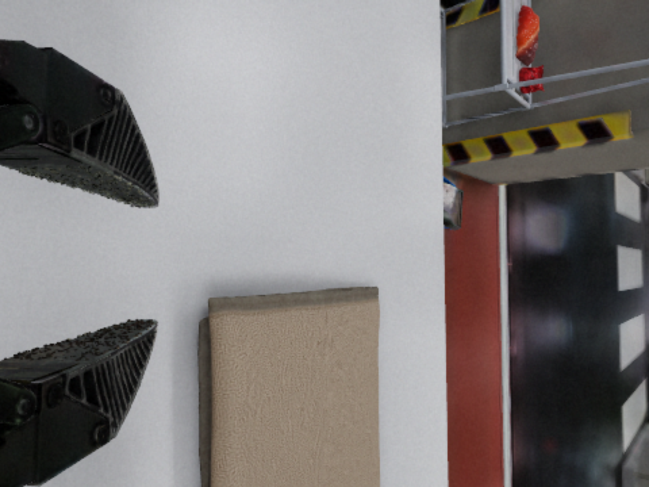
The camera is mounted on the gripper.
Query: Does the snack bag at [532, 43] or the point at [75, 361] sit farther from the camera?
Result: The snack bag at [532, 43].
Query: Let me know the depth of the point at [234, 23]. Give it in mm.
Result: Approximately 376 mm.
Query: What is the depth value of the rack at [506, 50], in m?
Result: Maybe 1.73 m.
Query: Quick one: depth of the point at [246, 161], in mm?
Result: I'd say 381 mm.
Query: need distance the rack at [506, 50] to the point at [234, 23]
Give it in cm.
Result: Roughly 162 cm in a straight line.
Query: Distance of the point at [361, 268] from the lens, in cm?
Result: The depth is 49 cm.
